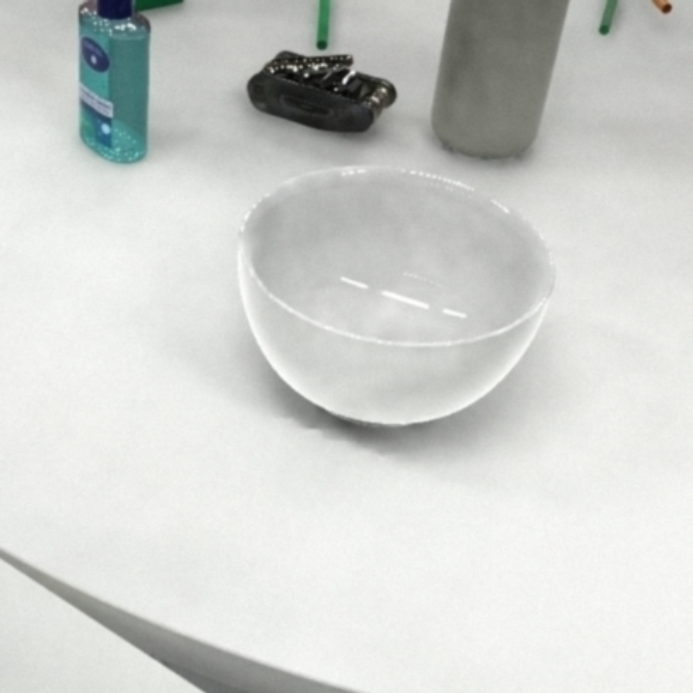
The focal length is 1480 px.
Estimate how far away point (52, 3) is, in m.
1.052
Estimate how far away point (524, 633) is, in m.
0.647
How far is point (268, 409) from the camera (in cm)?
74.5
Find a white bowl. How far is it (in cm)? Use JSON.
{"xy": [430, 331], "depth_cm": 77.9}
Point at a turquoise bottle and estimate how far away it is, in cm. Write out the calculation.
Position in the image: (119, 117)
Endpoints: (114, 19), (114, 161)
Apparent size = 161 − 19 = 142 px
Physical size ≈ 8.6 cm
Depth = focal length × physical size ÷ apparent size = 1480 × 8.6 ÷ 142 = 89.6 cm
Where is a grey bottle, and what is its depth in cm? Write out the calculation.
Position in the image: (493, 80)
Endpoints: (439, 64), (550, 84)
Apparent size = √((550 − 439)² + (84 − 64)²) = 113 px
Physical size ≈ 6.9 cm
Depth = focal length × physical size ÷ apparent size = 1480 × 6.9 ÷ 113 = 90.4 cm
